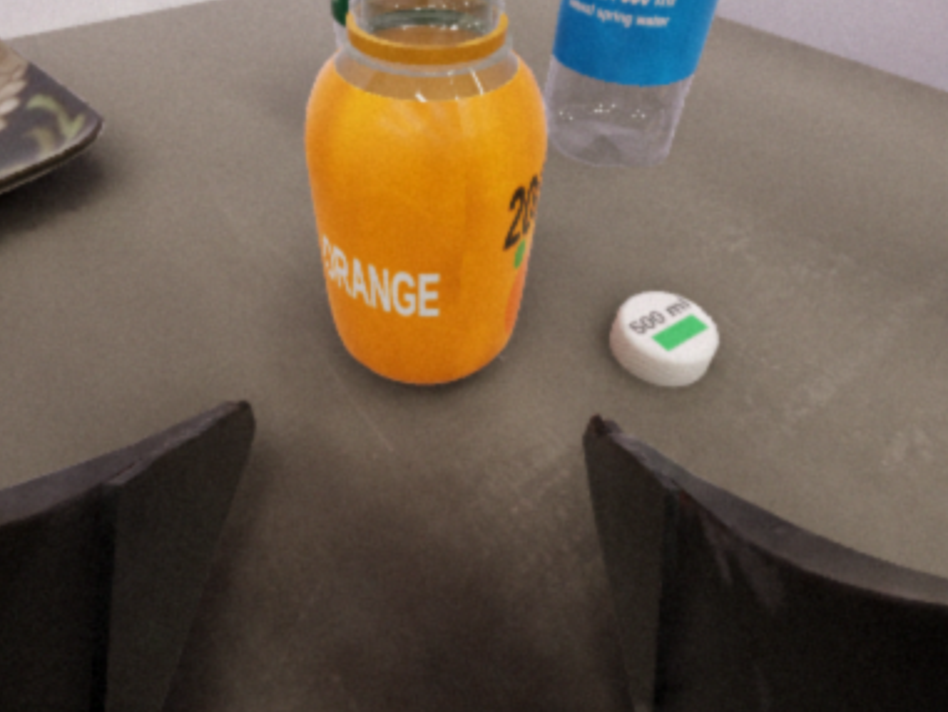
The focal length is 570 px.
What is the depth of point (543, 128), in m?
0.136
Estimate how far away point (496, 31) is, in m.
0.121
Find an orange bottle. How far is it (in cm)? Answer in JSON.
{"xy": [409, 153], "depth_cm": 11.9}
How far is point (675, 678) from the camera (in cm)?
9.5
